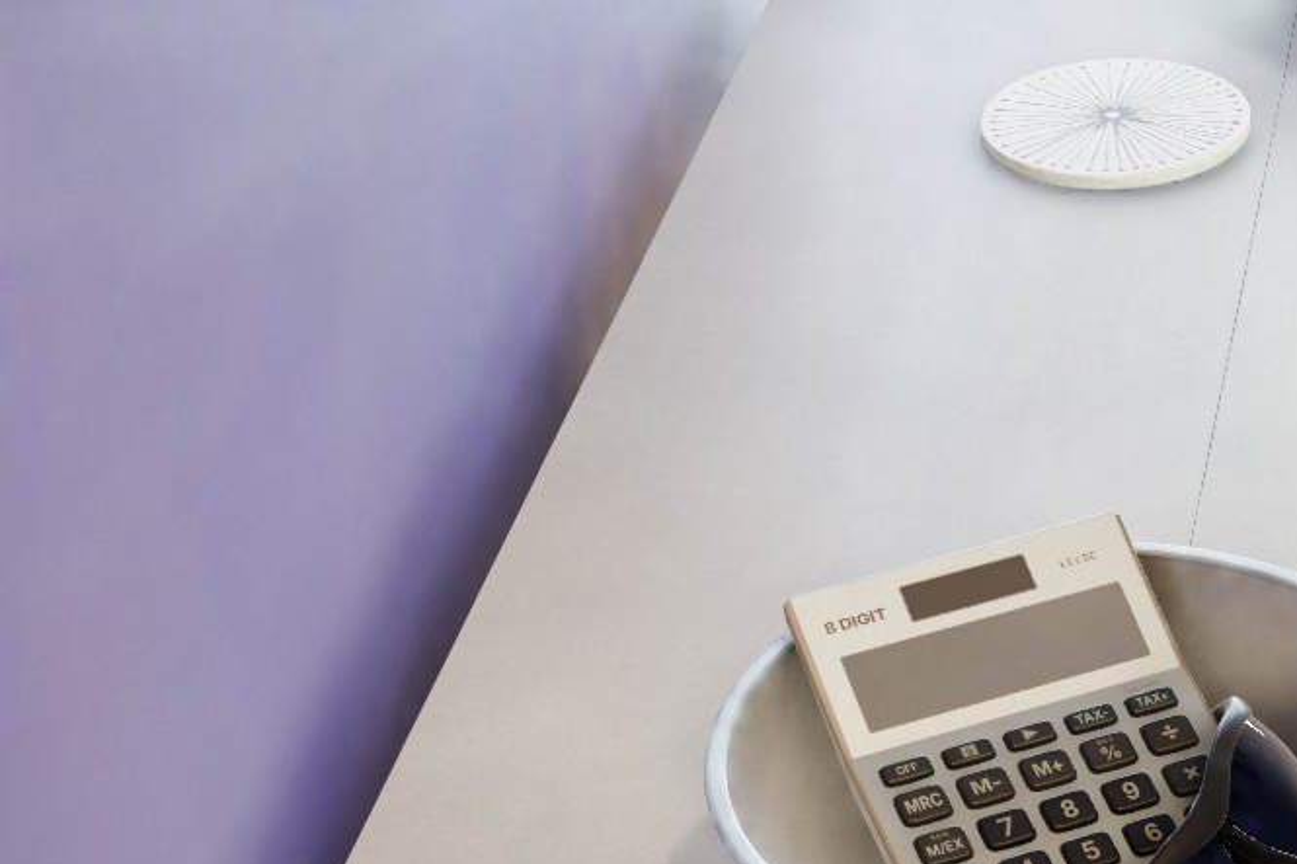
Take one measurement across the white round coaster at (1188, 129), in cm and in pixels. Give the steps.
True size ≈ 10.4 cm
Edges: (979, 123), (1250, 123)
Apparent size = 1250 - 979 = 271 px
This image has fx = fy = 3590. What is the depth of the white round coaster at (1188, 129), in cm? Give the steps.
Distance from the camera = focal length * true size / apparent size = 3590 * 10.4 / 271 = 137.8 cm
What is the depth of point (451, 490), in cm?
119.5
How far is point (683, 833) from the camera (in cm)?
103.6
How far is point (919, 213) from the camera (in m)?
1.345
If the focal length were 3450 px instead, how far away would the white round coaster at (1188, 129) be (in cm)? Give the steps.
Distance from the camera = focal length * true size / apparent size = 3450 * 10.4 / 271 = 132.4 cm
